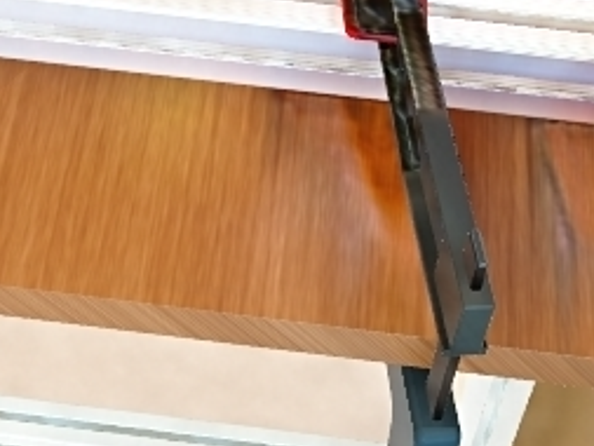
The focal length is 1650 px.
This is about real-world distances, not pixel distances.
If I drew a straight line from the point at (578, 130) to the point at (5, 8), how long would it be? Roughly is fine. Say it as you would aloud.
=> Twenty-four centimetres.
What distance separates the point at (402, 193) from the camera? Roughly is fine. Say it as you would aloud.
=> Sixty-seven centimetres.
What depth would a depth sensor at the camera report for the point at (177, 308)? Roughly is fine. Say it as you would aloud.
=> Sixty-two centimetres.
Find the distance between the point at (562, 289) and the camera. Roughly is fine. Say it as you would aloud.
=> Sixty-four centimetres.
